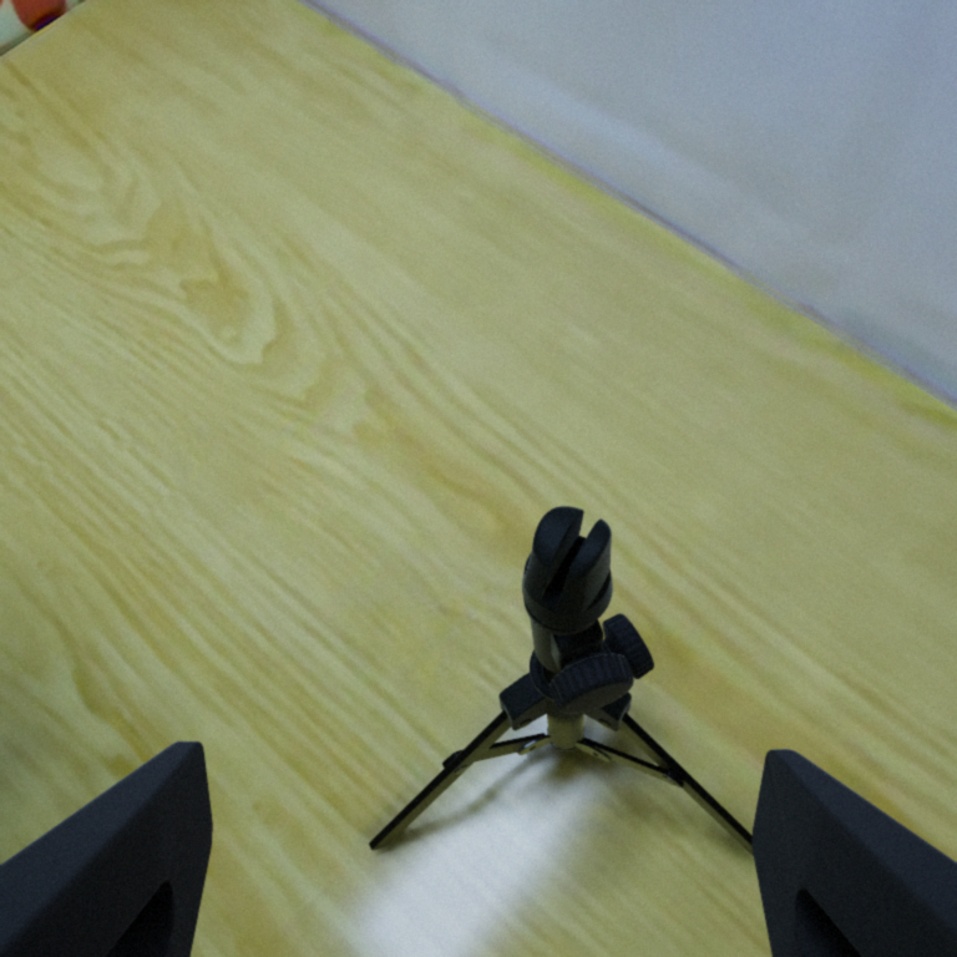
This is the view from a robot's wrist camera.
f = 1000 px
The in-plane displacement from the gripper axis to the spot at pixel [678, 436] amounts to 9.5 centimeters to the right and 10.4 centimeters down.
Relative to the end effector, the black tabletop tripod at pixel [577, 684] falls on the right.
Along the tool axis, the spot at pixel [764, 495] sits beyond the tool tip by 32.5 centimeters.
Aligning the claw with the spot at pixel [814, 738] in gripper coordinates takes 13.6 centimeters to the right and 18.7 centimeters down.
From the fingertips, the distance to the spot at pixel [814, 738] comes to 33.1 centimeters.
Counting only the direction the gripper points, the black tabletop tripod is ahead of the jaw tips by 13.0 centimeters.
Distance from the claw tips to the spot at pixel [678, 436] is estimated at 38.0 centimeters.
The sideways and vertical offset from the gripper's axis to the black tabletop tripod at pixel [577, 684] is 2.6 centimeters to the right and 8.2 centimeters down.
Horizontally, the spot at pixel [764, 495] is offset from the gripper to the right.
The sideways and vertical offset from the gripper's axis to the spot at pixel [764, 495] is 13.0 centimeters to the right and 12.1 centimeters down.
